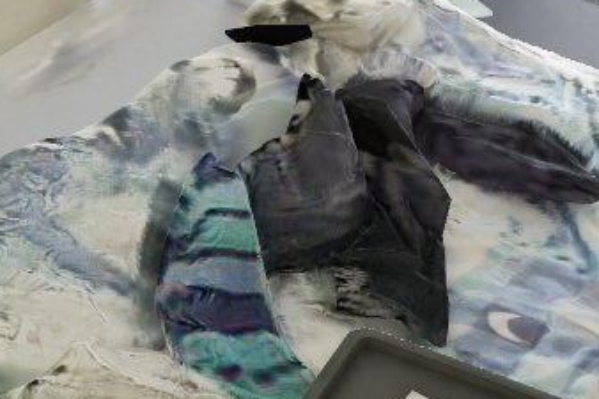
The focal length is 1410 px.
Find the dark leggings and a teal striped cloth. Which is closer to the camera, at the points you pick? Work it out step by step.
Dark leggings: pixel (504, 148), depth ≈ 205.0 cm
Teal striped cloth: pixel (213, 282), depth ≈ 175.4 cm
Compare the depths: 175.4 < 205.0
Closer: teal striped cloth
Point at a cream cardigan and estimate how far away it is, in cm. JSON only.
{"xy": [326, 4], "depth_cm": 221.6}
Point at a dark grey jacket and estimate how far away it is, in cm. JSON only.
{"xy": [367, 268], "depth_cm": 186.3}
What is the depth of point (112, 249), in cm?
184.3
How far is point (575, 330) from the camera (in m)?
1.831
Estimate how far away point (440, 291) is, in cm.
186.7
